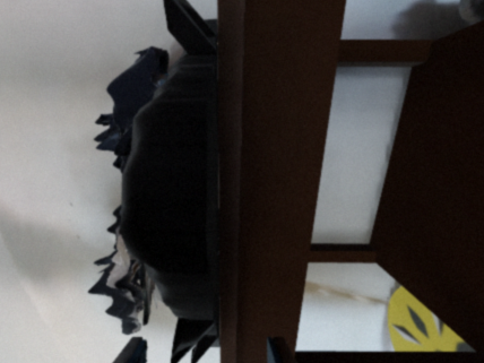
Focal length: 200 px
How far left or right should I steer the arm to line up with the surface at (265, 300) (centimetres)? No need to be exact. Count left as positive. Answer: -5
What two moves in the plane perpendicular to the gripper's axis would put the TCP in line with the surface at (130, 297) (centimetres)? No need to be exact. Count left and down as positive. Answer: 19, 11
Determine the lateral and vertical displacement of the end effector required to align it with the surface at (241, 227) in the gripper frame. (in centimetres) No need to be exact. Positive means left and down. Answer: -2, -6
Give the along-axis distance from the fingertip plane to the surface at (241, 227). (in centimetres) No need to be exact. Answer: 9
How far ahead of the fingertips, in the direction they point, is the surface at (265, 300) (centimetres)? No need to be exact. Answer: 13
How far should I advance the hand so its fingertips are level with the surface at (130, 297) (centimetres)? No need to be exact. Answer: 31
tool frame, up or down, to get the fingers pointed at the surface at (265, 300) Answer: down
